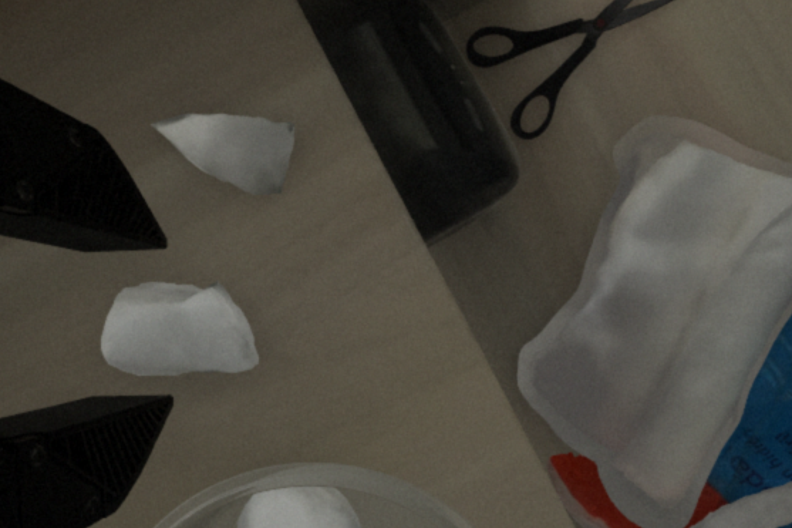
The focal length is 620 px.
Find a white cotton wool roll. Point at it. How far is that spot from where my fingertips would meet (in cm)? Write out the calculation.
Where the fingertips would meet: at (132, 323), depth ≈ 19.4 cm
White cotton wool roll: at (661, 366), depth ≈ 44.6 cm
Forward = object depth - fingertip depth = 44.6 - 19.4 = 25.2 cm
Right of the fingertips ≈ 28.1 cm
Down from the fingertips ≈ 1.9 cm
Straight-line distance = sqrt(forward^2 + right^2 + down^2) = sqrt(25.2^2 + 28.1^2 + 1.9^2) = 37.8 cm
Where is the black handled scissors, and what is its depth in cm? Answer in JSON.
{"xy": [555, 83], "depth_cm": 47.9}
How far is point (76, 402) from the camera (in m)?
0.181
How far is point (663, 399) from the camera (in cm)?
44.1
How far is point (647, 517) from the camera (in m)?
0.458
